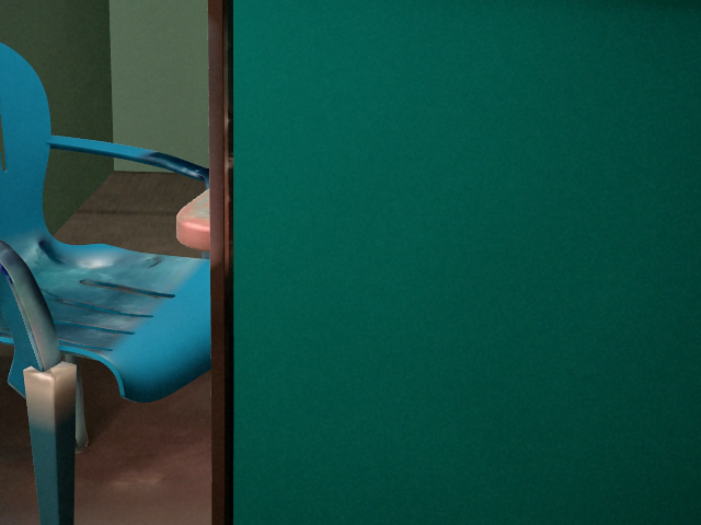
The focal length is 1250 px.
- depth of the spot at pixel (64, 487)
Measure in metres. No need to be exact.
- 1.8m
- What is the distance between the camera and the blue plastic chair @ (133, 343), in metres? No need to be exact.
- 1.9m
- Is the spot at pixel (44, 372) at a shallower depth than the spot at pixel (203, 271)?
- yes
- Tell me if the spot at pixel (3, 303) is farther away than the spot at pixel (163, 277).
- no
